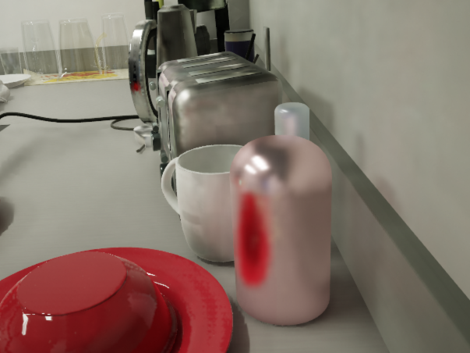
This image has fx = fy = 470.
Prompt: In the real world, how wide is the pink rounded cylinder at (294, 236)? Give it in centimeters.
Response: approximately 8.7 centimeters

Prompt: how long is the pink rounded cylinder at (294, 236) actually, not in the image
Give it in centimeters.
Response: approximately 16.8 centimeters

